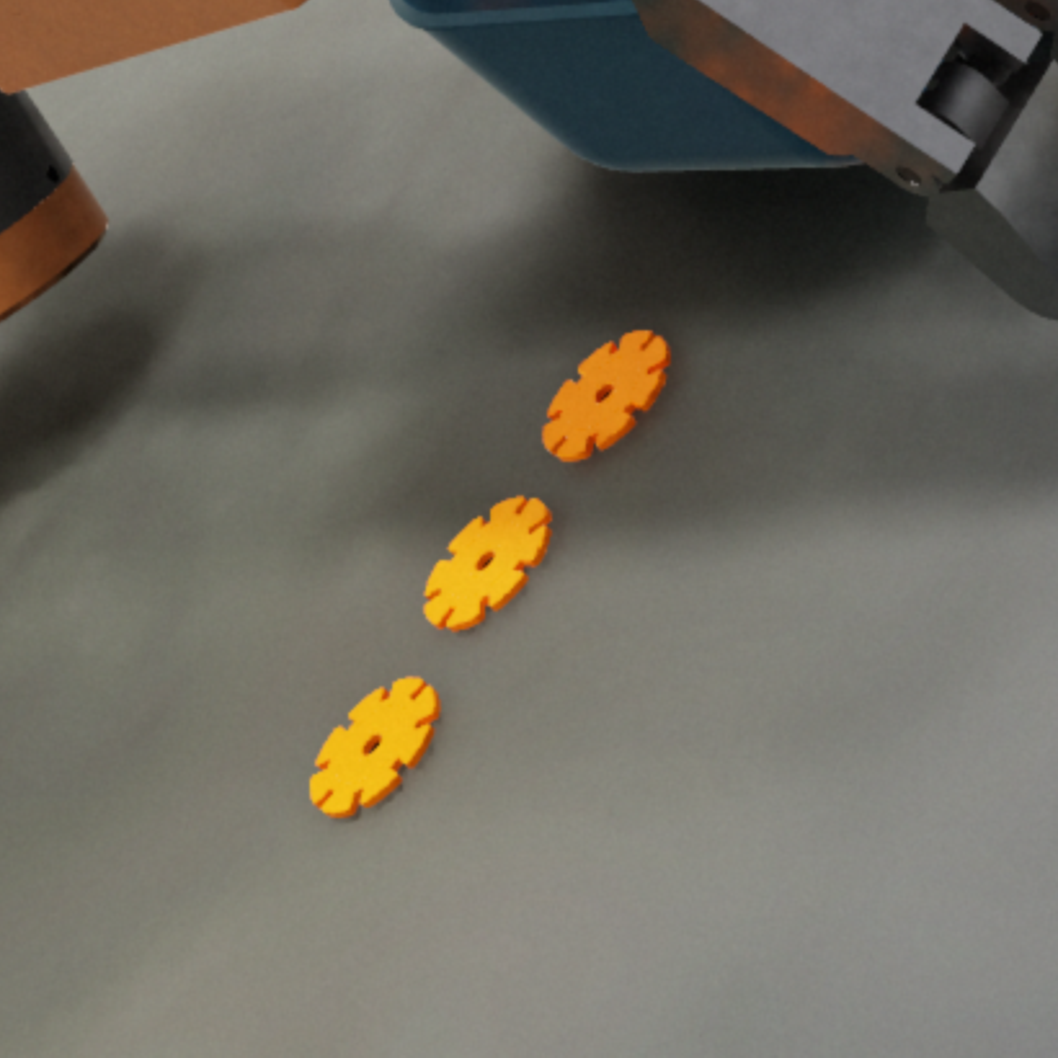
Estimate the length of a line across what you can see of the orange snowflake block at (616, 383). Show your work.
Real size: about 3.2 cm
Opposite edges: (555, 453), (660, 335)
Size in pixels = sqrt((660 - 555)^2 + (453 - 335)^2) = 158 px
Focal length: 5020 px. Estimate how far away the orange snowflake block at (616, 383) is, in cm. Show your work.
Distance from the camera = focal length * real size / size in pixels = 5020 * 3.2 / 158 = 101.7 cm
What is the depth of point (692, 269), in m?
1.027
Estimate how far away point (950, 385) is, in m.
0.934
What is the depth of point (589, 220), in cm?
107.0
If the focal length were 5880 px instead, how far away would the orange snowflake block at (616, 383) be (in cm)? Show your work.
Distance from the camera = focal length * real size / size in pixels = 5880 * 3.2 / 158 = 119.1 cm
